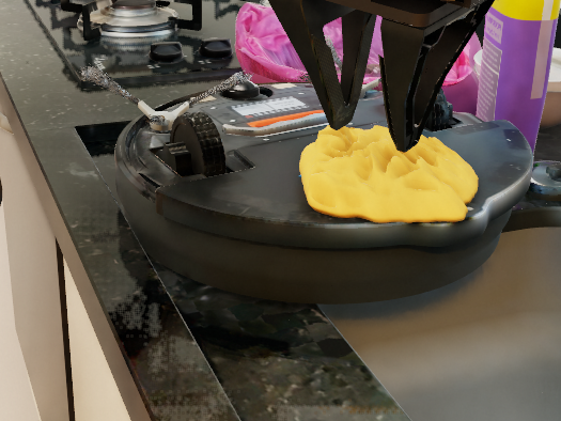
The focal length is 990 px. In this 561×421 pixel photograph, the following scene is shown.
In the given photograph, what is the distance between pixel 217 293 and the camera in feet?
2.349

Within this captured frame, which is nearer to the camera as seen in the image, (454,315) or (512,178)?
(512,178)

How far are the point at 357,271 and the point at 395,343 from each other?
199mm

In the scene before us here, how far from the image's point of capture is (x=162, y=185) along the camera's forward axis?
719 mm

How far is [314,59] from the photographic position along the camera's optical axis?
0.446 meters

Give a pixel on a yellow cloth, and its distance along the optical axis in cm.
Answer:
(431, 185), 67.5 cm

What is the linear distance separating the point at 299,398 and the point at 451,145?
280 mm

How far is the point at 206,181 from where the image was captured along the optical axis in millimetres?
714

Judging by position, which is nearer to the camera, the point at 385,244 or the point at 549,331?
the point at 385,244

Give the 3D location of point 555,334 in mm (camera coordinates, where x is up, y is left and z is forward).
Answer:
(-116, -255, 908)

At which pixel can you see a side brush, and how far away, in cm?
(167, 117), 83.2 cm

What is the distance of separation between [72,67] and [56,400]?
1.541ft

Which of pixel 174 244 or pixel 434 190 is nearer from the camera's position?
pixel 434 190

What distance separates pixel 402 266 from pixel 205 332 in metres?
0.144

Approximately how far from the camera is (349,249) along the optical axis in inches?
26.59

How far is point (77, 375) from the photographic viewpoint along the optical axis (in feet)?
3.682

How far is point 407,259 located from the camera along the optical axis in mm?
690

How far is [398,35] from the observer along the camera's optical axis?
1.313 ft

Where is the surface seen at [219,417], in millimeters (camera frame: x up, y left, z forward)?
(-116, 34, 558)
